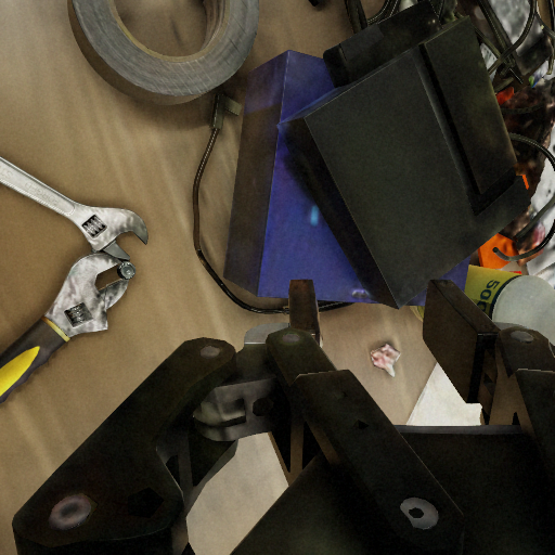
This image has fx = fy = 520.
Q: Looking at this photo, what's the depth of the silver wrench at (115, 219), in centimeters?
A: 39.9
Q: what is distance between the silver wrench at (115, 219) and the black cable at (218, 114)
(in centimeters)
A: 11.6
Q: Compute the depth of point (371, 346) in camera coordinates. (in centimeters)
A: 52.4
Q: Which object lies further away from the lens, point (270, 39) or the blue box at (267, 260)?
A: point (270, 39)
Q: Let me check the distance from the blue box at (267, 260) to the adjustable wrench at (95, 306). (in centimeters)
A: 13.9
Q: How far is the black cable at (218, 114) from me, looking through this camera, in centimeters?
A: 41.6
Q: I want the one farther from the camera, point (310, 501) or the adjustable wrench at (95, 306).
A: adjustable wrench at (95, 306)
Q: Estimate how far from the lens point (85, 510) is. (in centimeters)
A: 7.4
